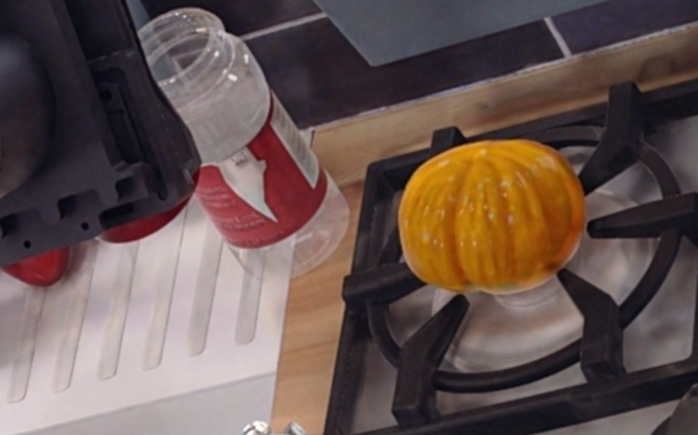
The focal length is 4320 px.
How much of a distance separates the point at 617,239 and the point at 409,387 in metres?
0.087

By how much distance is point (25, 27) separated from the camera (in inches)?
50.58

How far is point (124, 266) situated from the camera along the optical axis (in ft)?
5.062

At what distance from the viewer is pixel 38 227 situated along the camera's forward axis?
4.281ft

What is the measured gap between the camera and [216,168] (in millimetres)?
1461

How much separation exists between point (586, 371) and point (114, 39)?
0.611 ft

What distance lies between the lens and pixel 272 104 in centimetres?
146.7

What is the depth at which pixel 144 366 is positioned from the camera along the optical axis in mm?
1500

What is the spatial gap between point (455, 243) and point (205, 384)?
14.2 centimetres

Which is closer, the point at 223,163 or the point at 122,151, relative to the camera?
the point at 122,151

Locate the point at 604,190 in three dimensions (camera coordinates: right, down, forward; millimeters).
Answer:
(85, -9, 1434)

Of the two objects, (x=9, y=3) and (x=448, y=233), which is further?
(x=448, y=233)

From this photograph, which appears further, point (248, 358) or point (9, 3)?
point (248, 358)

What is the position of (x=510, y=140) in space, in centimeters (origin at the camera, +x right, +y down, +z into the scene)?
(5.2, -2.5, 140.1)

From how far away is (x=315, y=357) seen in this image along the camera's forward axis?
1.464 meters

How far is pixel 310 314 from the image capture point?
1481 millimetres

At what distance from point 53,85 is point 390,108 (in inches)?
10.67
